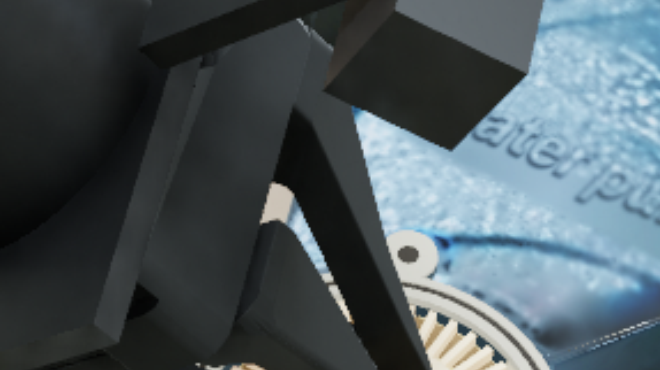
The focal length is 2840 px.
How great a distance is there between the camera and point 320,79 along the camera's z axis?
0.49 meters

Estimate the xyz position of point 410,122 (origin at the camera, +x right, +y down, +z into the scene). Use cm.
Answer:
(1.2, -0.9, 42.5)

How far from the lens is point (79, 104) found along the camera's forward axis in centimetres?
45.3

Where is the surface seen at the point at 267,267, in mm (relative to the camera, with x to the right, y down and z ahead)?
(-10, 14, 463)

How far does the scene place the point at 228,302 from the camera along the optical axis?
459 mm

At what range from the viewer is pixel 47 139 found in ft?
1.48

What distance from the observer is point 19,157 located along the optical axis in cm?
45.1

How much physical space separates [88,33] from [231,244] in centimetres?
4.2

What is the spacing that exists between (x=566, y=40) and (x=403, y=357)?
10.5 cm

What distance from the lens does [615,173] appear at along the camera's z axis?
0.59 meters

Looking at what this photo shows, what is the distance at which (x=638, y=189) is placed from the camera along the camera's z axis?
586 millimetres

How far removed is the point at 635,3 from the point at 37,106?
20.2 centimetres

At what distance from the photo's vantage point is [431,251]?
1.871 ft

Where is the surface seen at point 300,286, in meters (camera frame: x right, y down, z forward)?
(-0.005, 0.017, 0.472)

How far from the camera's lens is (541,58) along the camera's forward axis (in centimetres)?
60.5
